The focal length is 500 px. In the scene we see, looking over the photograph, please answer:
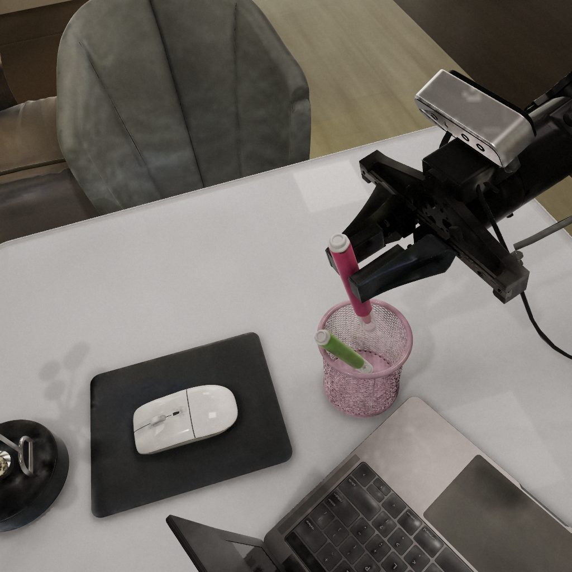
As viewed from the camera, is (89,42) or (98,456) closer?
(98,456)

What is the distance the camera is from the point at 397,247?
0.348m

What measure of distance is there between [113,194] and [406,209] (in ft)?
2.383

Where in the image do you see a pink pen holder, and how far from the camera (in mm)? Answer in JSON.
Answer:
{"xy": [383, 376], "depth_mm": 437}

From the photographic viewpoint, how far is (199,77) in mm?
979

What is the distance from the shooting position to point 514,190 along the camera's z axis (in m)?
0.346

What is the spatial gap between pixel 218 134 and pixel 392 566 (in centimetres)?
85.1

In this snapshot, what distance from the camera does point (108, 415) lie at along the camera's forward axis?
21.08 inches

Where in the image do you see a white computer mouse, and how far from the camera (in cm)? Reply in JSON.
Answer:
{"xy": [217, 414], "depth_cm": 50.0}

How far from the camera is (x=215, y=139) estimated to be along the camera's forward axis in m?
1.033

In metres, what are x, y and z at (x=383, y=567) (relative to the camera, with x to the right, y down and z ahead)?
(0.082, 0.237, 0.421)

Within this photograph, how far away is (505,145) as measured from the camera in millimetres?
278

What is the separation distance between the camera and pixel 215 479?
485mm

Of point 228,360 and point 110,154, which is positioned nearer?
point 228,360

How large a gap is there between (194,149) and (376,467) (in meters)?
0.778

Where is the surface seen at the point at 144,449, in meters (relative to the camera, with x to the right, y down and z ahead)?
(-0.140, 0.162, 0.494)

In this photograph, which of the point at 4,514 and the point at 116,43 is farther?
the point at 116,43

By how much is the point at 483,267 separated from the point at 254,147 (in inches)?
31.02

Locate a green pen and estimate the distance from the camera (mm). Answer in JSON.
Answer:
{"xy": [322, 338], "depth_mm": 434}

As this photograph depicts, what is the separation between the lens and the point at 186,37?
3.109 ft
